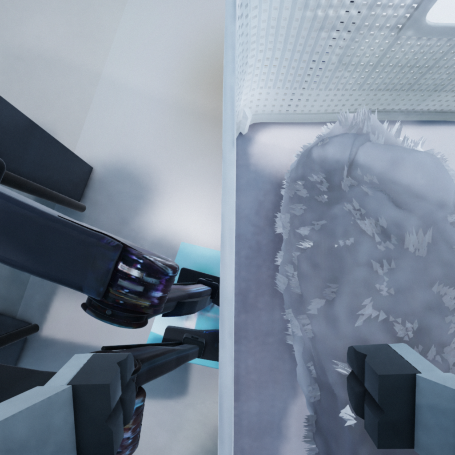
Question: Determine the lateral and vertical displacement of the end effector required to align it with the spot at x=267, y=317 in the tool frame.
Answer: Aligning the claw with the spot at x=267, y=317 in the gripper's frame takes 2.4 cm to the right and 2.8 cm down.

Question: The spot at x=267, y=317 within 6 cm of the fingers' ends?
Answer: no

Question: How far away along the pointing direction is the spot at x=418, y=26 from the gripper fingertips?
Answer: 6.2 cm or so.

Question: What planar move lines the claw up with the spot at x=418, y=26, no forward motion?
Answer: Move 8.3 cm to the right and 12.6 cm up.

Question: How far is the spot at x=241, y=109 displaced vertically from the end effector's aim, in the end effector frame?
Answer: Around 10.6 cm up, I think.

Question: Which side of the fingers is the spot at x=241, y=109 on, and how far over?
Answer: Estimate: 0.6 cm to the right.

